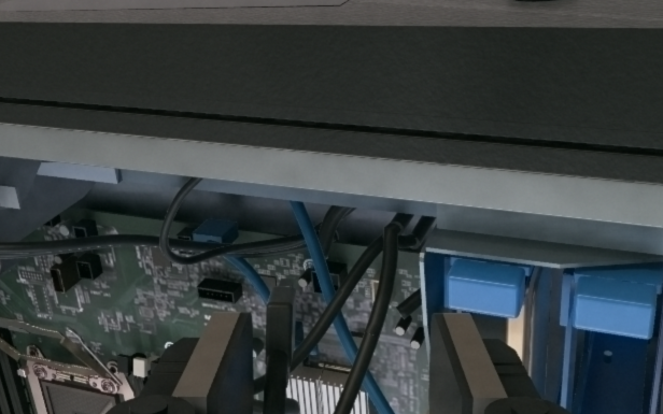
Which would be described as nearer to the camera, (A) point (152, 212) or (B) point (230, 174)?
(B) point (230, 174)

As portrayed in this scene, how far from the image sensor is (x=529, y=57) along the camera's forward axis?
16.0 cm

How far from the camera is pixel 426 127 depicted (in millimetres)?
175

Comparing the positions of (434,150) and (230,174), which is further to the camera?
(230,174)

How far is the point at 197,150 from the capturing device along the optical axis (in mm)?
202

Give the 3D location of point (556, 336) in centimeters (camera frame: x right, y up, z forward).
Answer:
(7.3, -4.2, 27.0)

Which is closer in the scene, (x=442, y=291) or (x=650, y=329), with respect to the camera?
(x=650, y=329)

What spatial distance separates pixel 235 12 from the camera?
0.201 meters

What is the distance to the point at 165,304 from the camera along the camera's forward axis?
44.1 cm

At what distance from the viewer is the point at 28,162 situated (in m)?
0.287

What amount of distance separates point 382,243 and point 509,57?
4.45 inches

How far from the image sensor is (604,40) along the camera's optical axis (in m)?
0.153

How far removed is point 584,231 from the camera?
0.630ft

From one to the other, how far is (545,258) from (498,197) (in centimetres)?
2.2

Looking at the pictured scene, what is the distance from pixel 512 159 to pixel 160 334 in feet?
1.044

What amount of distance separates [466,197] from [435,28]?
3.8cm

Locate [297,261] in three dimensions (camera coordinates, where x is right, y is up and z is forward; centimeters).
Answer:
(-1.6, -2.6, 39.6)
